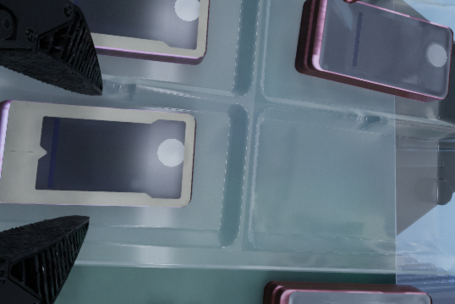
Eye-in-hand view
Q: Determine if the end effector, advanced 4 inches along its pointing direction, would still be short of the spot at pixel [327, 289]. Write 1 for yes and 0 for no.
A: 0
Q: Do you need to move left to be aligned with the spot at pixel [327, 289]? Write 1 for yes and 0 for no.
A: 0
Q: Compared with the jaws, is the spot at pixel [341, 66] on the left or the right?
A: right
Q: How far is the spot at pixel [386, 290] from where the fingertips are?
A: 7.6 inches
